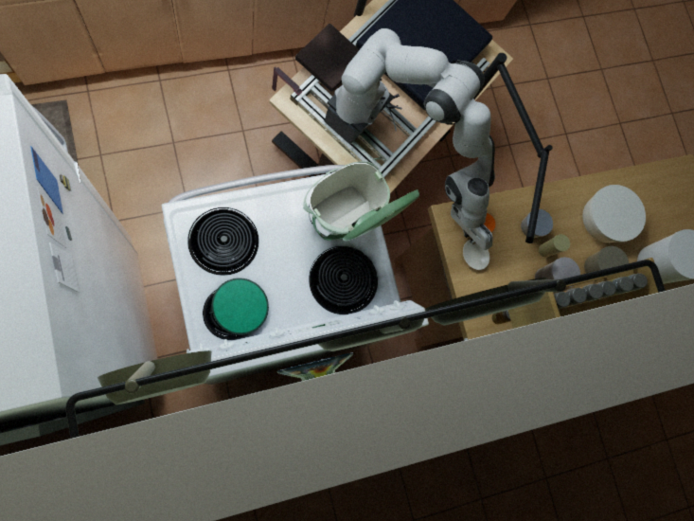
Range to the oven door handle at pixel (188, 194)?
2.24 metres
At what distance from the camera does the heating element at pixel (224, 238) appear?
2.16 metres
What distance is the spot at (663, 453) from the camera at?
3.23 metres
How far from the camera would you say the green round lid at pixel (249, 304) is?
2.11 metres
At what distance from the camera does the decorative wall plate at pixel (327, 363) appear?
1.57 metres
